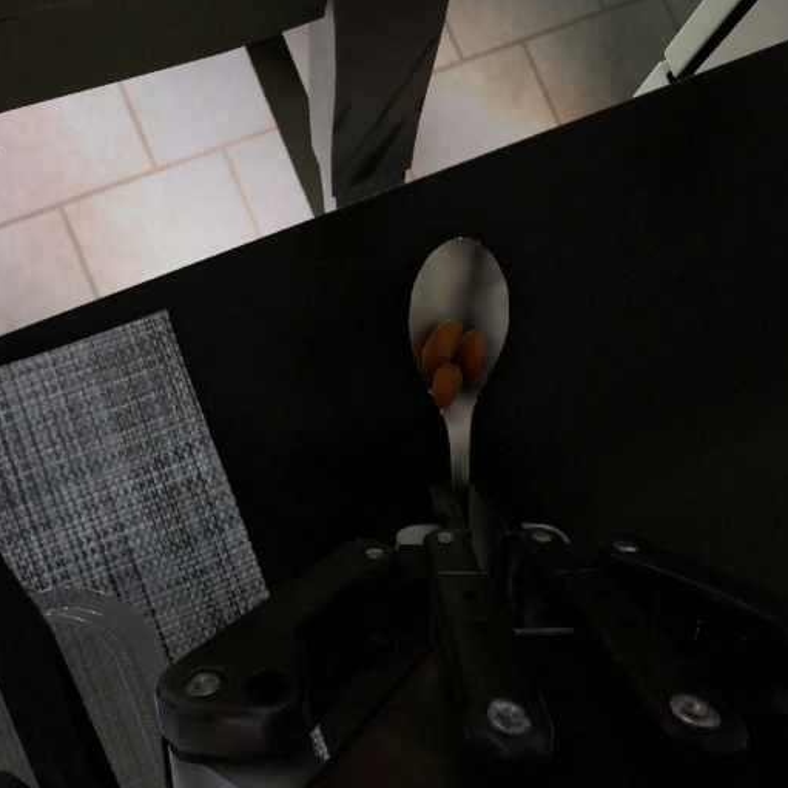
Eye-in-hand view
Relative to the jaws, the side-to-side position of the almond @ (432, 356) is 0.8 cm left.
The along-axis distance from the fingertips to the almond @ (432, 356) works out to 1.2 cm.
